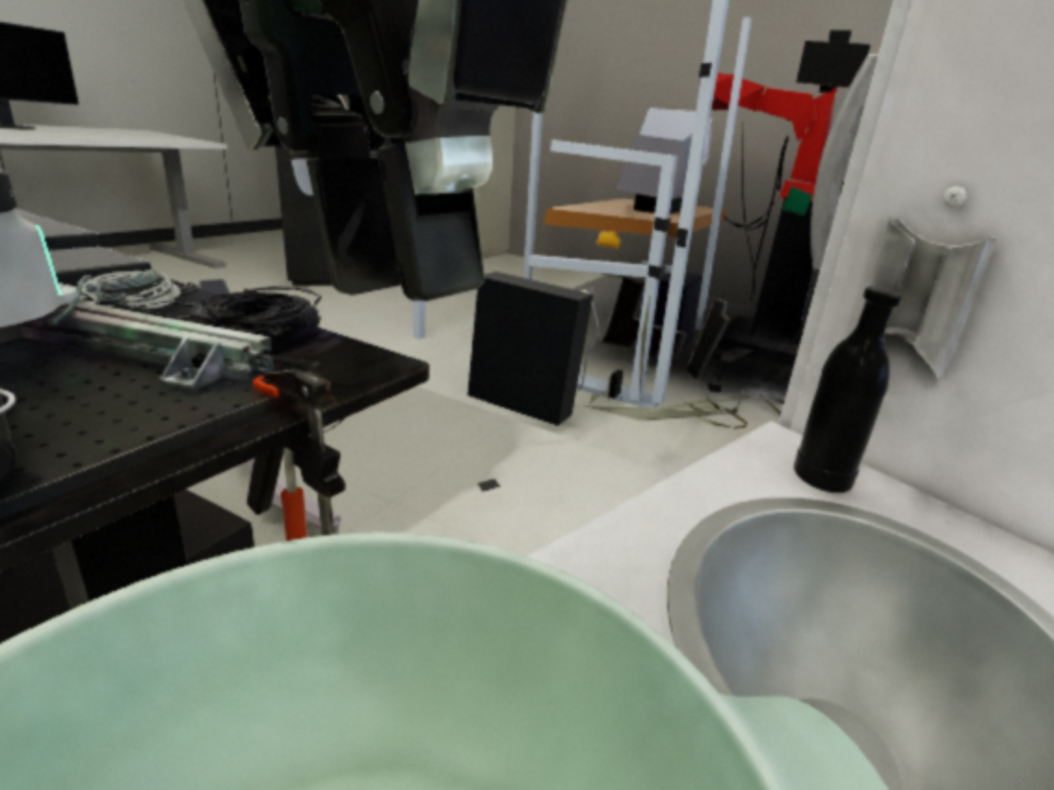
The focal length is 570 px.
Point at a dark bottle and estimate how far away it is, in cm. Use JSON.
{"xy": [837, 393], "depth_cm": 28.2}
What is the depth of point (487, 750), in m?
0.113
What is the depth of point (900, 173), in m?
0.293
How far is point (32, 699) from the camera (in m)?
0.081
